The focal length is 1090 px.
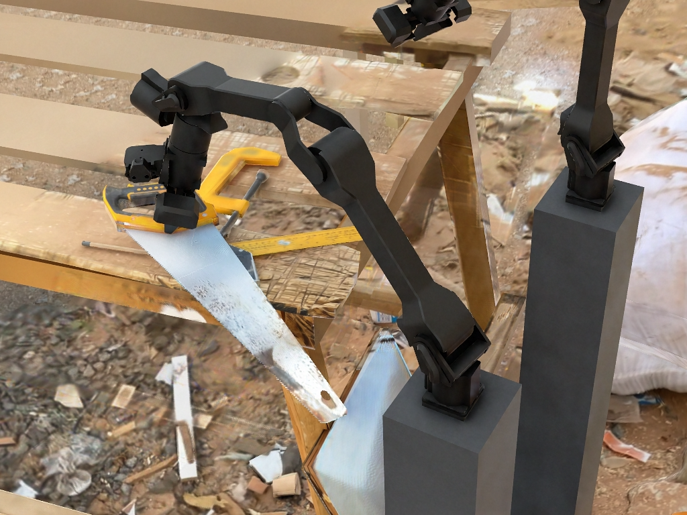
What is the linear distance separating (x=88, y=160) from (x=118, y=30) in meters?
0.502

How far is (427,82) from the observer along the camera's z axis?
2127 mm

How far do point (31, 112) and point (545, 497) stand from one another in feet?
4.186

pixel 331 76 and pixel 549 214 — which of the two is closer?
pixel 549 214

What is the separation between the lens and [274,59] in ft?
7.309

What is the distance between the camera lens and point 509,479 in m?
1.582

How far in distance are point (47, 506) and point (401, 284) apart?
132.3 cm

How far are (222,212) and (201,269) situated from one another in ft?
0.801

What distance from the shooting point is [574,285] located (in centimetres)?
183.8

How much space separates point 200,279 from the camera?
5.120ft

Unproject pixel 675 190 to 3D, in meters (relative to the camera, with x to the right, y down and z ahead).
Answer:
(0.765, -0.155, 2.499)

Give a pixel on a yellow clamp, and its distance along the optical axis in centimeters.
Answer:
[240, 158], 190.9 centimeters

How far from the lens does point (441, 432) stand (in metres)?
1.418

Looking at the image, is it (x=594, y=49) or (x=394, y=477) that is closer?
(x=394, y=477)

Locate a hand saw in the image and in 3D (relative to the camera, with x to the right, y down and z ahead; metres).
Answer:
[198, 269], at (-0.211, 0.017, 1.578)

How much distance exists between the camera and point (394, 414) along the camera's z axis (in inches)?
56.96

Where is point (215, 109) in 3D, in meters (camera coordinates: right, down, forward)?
(-0.172, -0.198, 1.453)

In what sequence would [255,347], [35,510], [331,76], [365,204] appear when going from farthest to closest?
[35,510] → [331,76] → [255,347] → [365,204]

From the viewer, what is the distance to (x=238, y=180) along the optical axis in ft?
6.209
